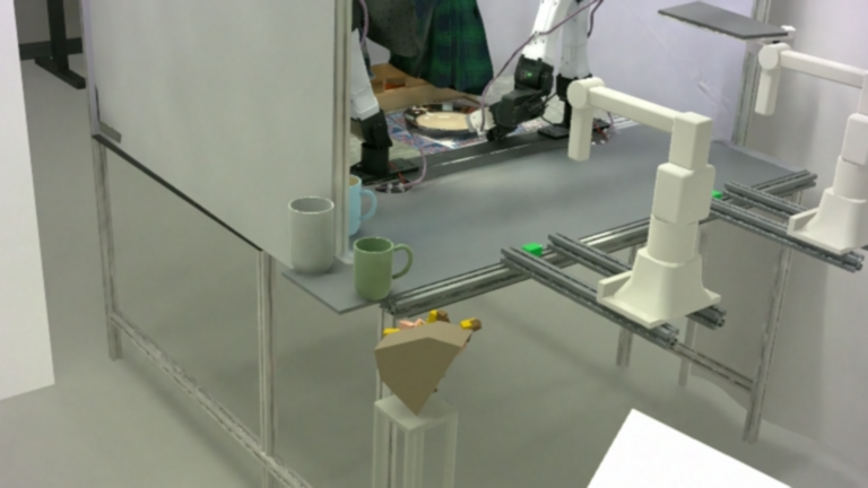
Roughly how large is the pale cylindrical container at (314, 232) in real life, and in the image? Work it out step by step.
Real size ≈ 13.9 cm
Edges: (310, 196), (310, 273)
Size in pixels = 273 − 196 = 77 px
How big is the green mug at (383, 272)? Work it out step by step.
Real size ≈ 10.2 cm
Edges: (383, 238), (383, 297)
Size in pixels = 297 − 238 = 59 px
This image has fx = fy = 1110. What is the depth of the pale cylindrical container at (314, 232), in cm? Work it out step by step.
Distance = focal length × real size / size in pixels = 1110 × 13.9 / 77 = 200.4 cm
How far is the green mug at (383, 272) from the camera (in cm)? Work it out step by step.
Distance = focal length × real size / size in pixels = 1110 × 10.2 / 59 = 191.9 cm
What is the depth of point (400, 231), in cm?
217.8
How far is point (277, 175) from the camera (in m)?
2.15
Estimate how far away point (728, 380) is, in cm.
293.9
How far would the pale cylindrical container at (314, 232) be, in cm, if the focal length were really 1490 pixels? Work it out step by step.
Distance = focal length × real size / size in pixels = 1490 × 13.9 / 77 = 269.0 cm
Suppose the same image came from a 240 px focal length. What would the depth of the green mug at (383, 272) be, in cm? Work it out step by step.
Distance = focal length × real size / size in pixels = 240 × 10.2 / 59 = 41.5 cm
